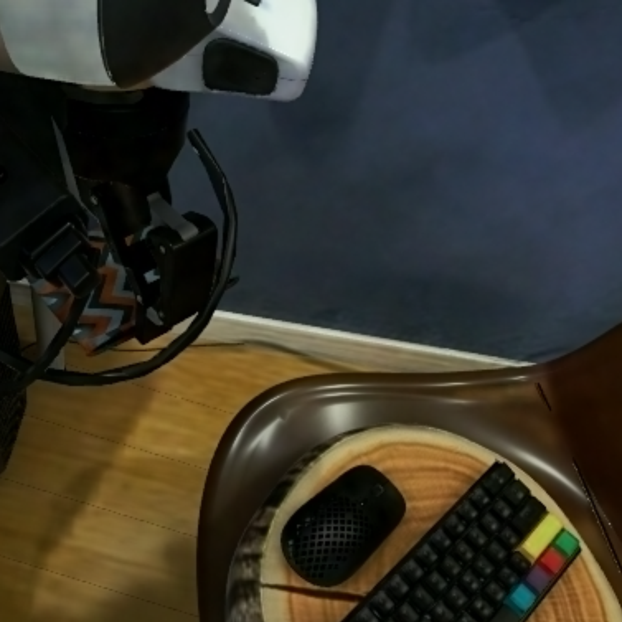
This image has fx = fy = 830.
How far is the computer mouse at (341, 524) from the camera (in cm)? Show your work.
Actual span: about 6.6 cm
Opposite edges: (313, 496), (372, 555)
Apparent span = sqrt((372 - 313)^2 + (555 - 496)^2) = 83 px
Depth = focal length * actual span / apparent span = 830 * 6.6 / 83 = 66.0 cm
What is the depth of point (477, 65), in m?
1.023
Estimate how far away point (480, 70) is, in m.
1.028
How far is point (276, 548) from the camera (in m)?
0.677
